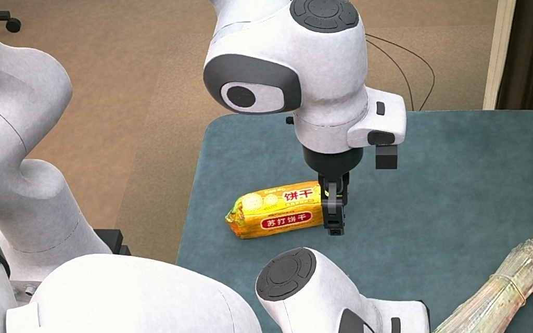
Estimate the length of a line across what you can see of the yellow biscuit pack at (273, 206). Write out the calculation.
Actual span ≈ 7.2 cm
Edge pixels: (270, 188), (278, 232)
Apparent span = sqrt((278 - 270)^2 + (232 - 188)^2) = 45 px
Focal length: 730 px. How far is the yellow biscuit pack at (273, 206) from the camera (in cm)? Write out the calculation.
Distance = focal length * actual span / apparent span = 730 * 7.2 / 45 = 116.8 cm
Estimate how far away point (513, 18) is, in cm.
159.8
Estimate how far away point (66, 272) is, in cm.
43.9
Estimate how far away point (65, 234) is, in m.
1.03
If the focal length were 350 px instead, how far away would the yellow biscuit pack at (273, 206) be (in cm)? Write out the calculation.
Distance = focal length * actual span / apparent span = 350 * 7.2 / 45 = 56.0 cm
